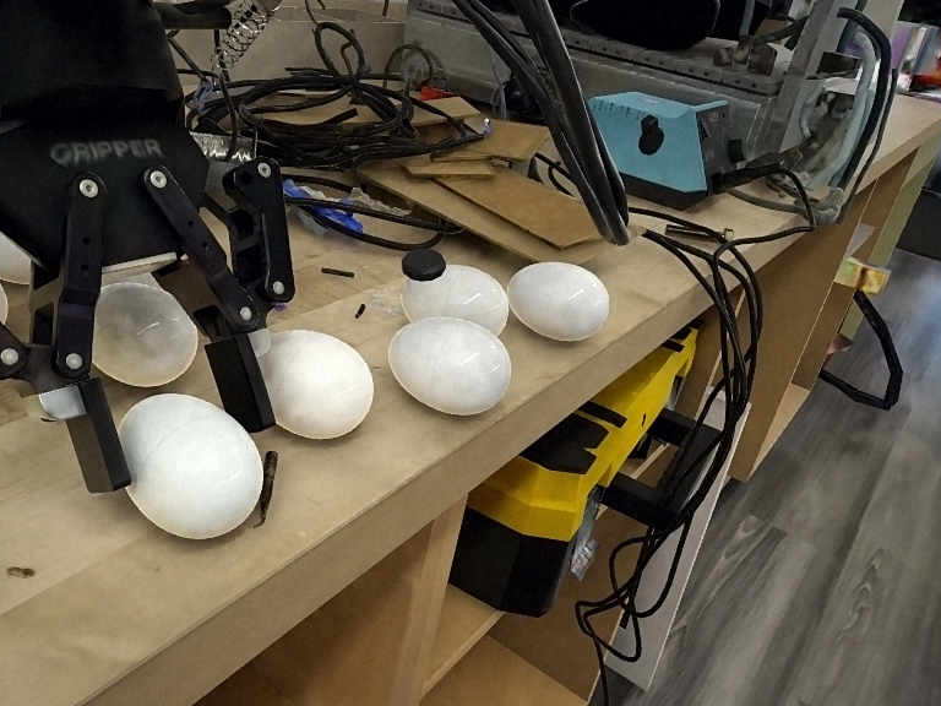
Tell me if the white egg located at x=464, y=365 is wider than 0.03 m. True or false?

true

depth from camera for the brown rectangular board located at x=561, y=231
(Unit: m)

approximately 0.570 m

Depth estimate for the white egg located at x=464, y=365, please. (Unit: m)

approximately 0.370 m

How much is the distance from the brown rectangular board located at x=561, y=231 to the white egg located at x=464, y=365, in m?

approximately 0.233 m

